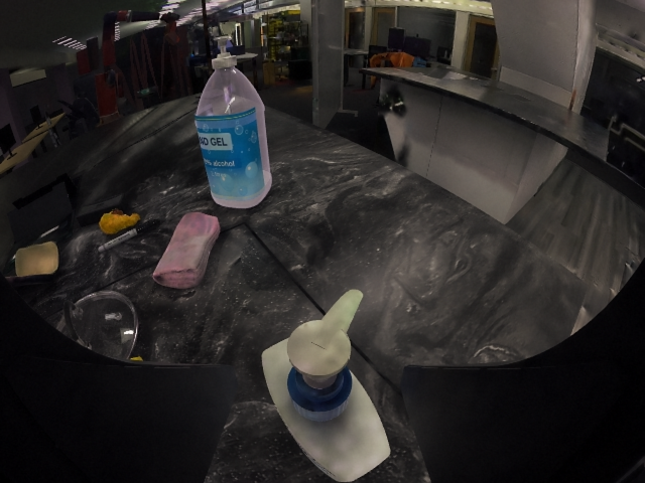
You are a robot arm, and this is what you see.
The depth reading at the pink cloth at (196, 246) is 404 mm.
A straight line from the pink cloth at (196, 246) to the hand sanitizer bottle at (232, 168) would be 142 mm long.
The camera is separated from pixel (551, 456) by 25 mm.
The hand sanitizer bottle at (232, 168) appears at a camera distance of 453 mm.
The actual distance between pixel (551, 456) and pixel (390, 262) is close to 397 mm.
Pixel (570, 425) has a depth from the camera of 24 mm.
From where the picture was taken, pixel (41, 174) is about 753 mm away.
